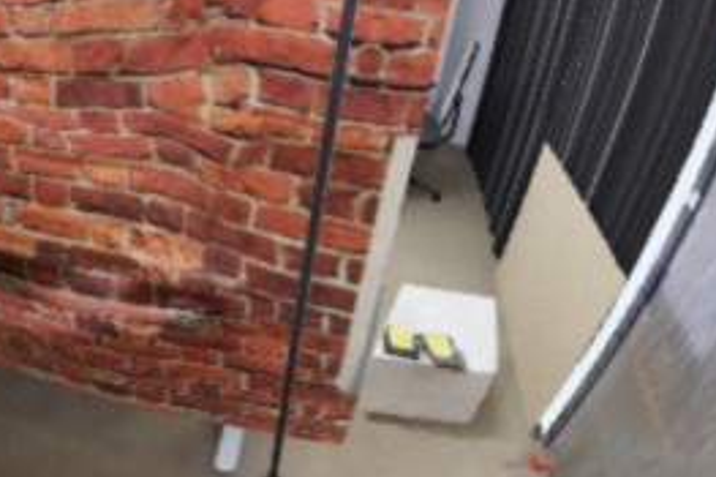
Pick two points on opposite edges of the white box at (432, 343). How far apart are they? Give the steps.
Real size ≈ 51.8 cm
Edge pixels: (421, 419), (441, 291)
Apparent size = √((441 - 421)² + (419 - 291)²) = 130 px
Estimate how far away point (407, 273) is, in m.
2.718
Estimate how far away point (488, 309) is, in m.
2.060
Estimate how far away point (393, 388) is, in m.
1.865
